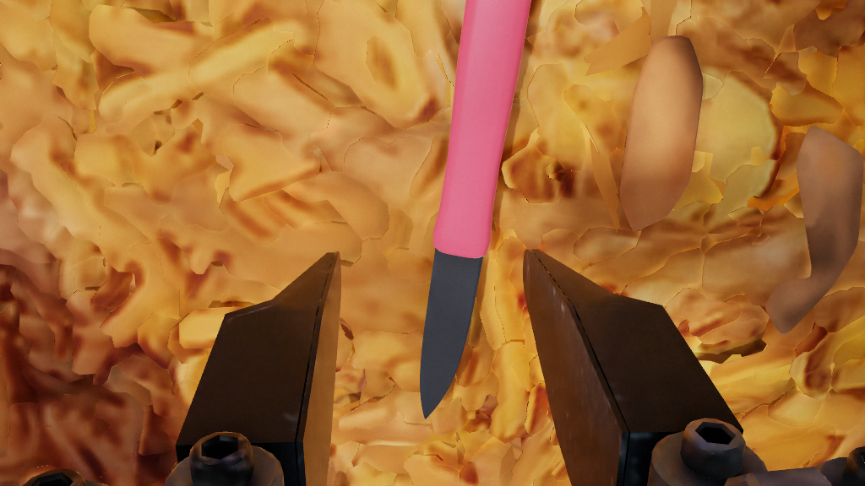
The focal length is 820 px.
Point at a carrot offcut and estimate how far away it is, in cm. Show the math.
Position in the image: (828, 156)
Endpoints: (801, 320), (840, 139)
Size in the image = sqrt((840 - 801)**2 + (320 - 139)**2) = 185 px
Physical size ~ 5.5 cm
Distance from the camera = focal length * physical size / size in the image = 820 * 5.5 / 185 = 24.4 cm
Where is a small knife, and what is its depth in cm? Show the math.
Position in the image: (461, 204)
Endpoints: (440, 203), (492, 212)
Size in the image = sqrt((492 - 440)**2 + (212 - 203)**2) = 53 px
Physical size ~ 1.6 cm
Distance from the camera = focal length * physical size / size in the image = 820 * 1.6 / 53 = 24.8 cm
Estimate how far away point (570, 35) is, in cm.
24.5
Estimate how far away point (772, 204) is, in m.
0.251
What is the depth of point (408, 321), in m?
0.286
